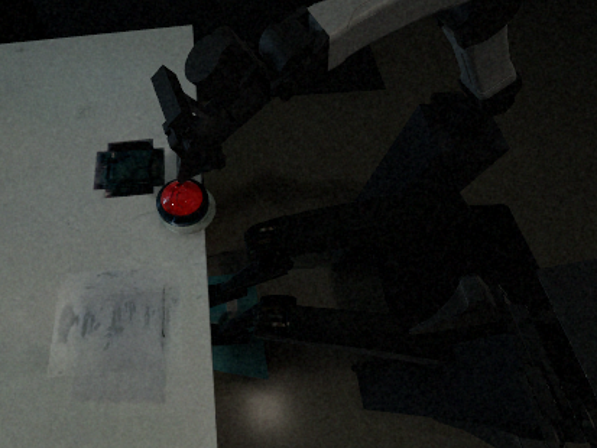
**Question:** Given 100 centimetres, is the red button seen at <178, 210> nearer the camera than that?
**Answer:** Yes

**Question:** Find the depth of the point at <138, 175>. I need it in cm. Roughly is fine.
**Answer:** 63 centimetres

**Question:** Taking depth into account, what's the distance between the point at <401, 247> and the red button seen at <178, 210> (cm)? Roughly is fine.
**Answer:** 67 centimetres

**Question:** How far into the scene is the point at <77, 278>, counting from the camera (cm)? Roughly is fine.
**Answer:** 50 centimetres

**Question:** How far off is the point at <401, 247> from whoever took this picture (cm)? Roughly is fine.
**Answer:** 102 centimetres

